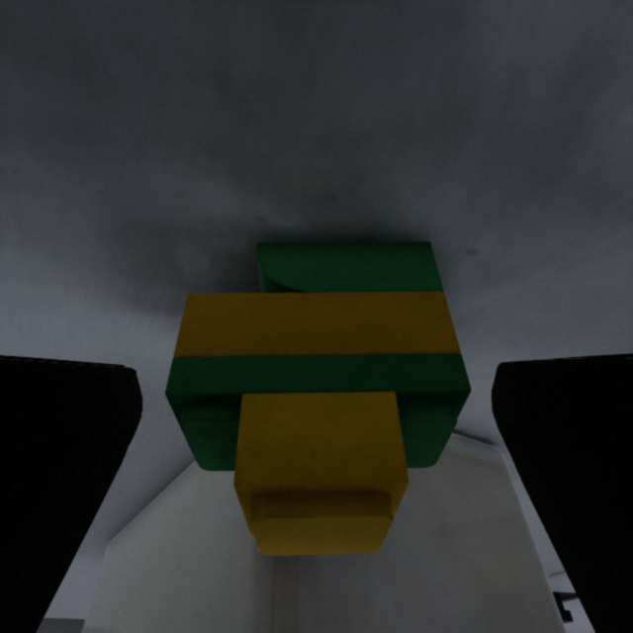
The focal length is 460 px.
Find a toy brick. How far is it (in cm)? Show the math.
Position in the image: (213, 335)
Endpoints: (180, 325), (452, 322)
Size in the image = √((452 - 180)² + (325 - 322)²) = 272 px
Real size ≈ 6.4 cm
Depth = focal length · real size / size in the image = 460 · 6.4 / 272 = 10.8 cm
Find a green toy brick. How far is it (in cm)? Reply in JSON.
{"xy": [426, 413], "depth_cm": 9.5}
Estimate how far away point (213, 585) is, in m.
0.153
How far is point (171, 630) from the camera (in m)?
0.169
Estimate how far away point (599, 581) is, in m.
0.067
